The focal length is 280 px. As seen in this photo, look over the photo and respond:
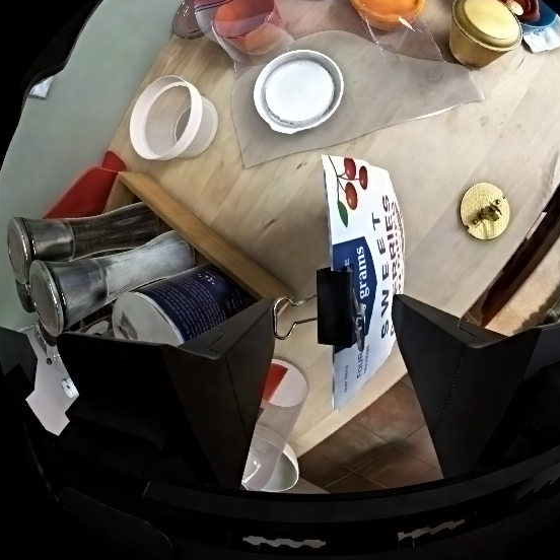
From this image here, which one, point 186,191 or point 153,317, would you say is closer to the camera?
point 153,317

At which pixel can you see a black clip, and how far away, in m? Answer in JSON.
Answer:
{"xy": [330, 321], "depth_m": 0.112}

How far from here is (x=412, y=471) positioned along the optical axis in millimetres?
1365

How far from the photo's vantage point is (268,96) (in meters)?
0.256

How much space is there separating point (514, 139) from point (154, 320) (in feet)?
1.236

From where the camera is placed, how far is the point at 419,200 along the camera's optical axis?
9.85 inches

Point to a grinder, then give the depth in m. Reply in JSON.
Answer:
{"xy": [105, 278], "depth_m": 0.224}

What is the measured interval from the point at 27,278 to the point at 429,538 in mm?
306

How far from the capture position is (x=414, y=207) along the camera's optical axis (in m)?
0.254

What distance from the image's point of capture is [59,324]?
0.176 metres

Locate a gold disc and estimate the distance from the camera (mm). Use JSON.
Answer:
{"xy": [474, 206], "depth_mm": 229}

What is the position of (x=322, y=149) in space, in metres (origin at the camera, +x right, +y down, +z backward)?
(0.042, -0.134, -0.269)

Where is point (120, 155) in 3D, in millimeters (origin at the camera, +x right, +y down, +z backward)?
(-249, -183, -359)

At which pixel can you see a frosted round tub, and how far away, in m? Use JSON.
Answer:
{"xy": [173, 125], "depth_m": 0.315}

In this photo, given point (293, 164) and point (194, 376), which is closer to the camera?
point (194, 376)

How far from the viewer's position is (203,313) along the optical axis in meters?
0.227

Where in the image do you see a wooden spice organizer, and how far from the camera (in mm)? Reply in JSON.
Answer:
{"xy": [229, 263], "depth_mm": 290}

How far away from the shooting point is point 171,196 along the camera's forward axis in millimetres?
338

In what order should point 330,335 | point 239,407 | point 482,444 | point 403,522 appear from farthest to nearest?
point 330,335 > point 239,407 > point 482,444 > point 403,522

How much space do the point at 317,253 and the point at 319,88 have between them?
6.85 inches

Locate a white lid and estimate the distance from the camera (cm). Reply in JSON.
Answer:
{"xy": [295, 99], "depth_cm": 24.9}

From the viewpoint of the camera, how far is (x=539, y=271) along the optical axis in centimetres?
25.7

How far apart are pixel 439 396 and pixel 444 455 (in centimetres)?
1.9
